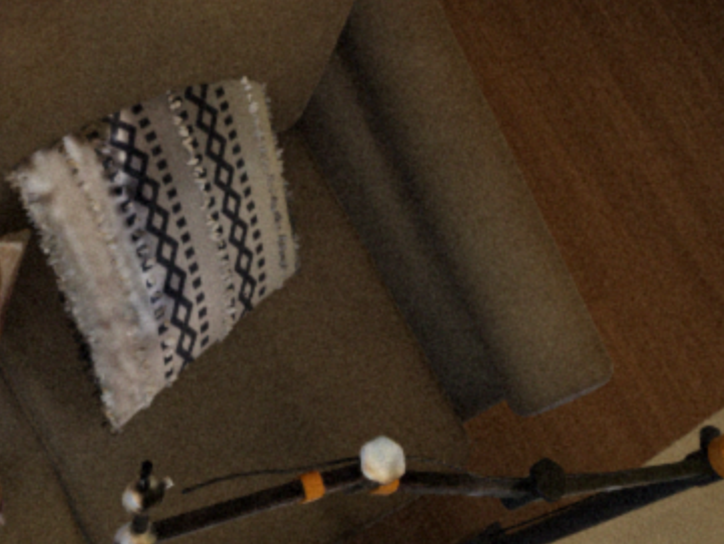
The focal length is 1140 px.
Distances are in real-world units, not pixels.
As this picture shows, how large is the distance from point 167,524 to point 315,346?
1.057 m

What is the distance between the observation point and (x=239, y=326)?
1890 millimetres

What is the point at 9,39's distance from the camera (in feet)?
4.597

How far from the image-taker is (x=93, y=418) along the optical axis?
170.0cm

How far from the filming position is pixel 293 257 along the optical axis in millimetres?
1874

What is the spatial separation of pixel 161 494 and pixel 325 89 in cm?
135.5

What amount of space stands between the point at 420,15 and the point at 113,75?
0.670m

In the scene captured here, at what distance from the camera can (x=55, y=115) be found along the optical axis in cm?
150.8

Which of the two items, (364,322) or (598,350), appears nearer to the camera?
(598,350)

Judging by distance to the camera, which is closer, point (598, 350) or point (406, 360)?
point (598, 350)

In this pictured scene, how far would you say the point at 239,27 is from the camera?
169.0 centimetres

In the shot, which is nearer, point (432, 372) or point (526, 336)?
point (526, 336)

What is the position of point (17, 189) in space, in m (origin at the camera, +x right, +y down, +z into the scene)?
(-0.464, -0.111, 1.521)

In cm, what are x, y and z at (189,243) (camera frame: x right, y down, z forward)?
(-25.3, -4.1, 166.8)

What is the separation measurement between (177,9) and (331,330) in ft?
2.123

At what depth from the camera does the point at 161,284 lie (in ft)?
5.357

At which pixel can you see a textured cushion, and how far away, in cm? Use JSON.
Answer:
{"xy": [189, 219], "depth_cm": 166.9}

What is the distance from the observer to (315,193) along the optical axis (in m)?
2.107
